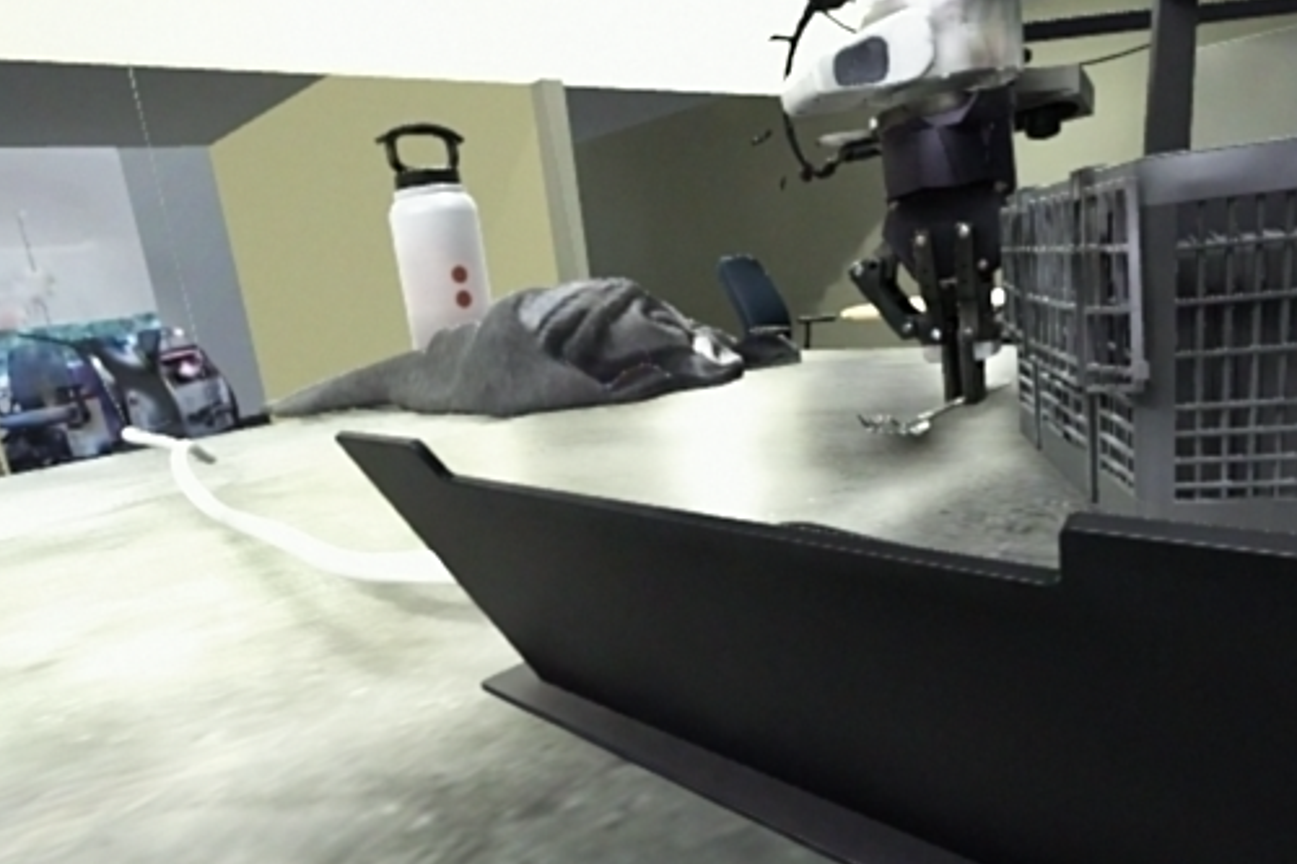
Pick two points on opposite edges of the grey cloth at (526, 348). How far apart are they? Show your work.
Actual size ≈ 11.4 cm
Edge pixels: (520, 290), (534, 414)
Size in the image = sqrt((534 - 520)^2 + (414 - 290)^2) = 125 px
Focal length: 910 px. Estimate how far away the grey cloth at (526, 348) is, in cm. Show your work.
Depth = focal length * actual size / size in the image = 910 * 11.4 / 125 = 83.0 cm
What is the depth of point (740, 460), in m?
0.502
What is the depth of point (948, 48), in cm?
48.1
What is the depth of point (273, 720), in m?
0.251
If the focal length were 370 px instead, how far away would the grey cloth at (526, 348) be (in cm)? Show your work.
Depth = focal length * actual size / size in the image = 370 * 11.4 / 125 = 33.7 cm
